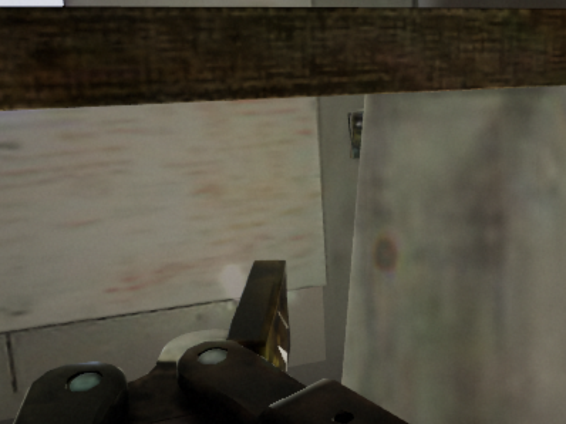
sideways alignment to the spot at 369,198 (centimetres; positive means left)	2
the spot at 455,97 fingertip range (centimetres)	4
